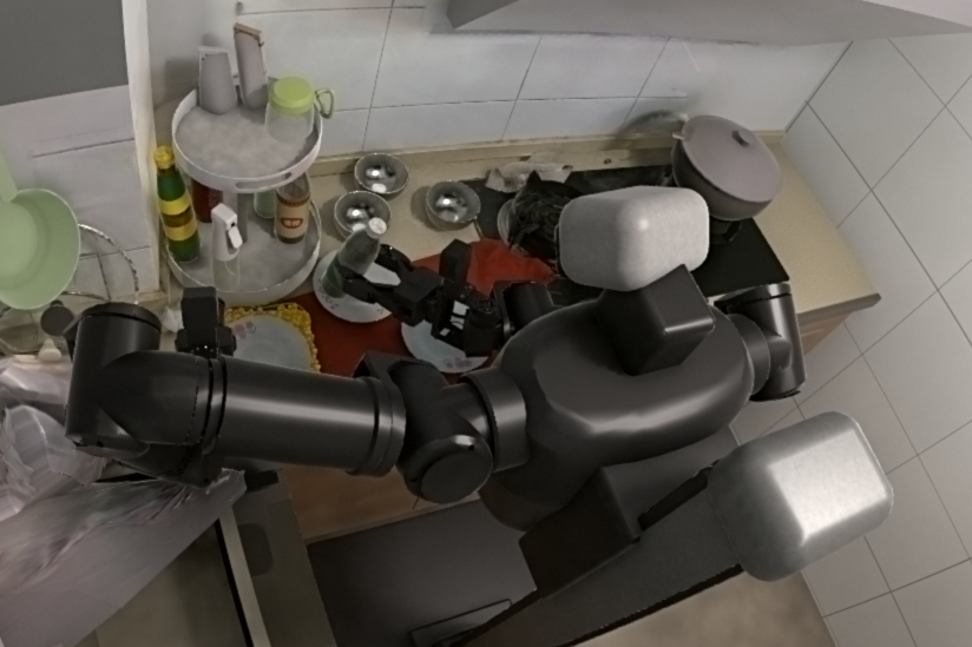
The green ladle at (x=1, y=242) and the grey pot lid at (x=756, y=167) sit about 144.4 cm from each other.
The longest visible dimension of the grey pot lid at (x=756, y=167) is 26.7 cm.
The nearer to the camera, of the green ladle and the grey pot lid at (x=756, y=167), is the green ladle.
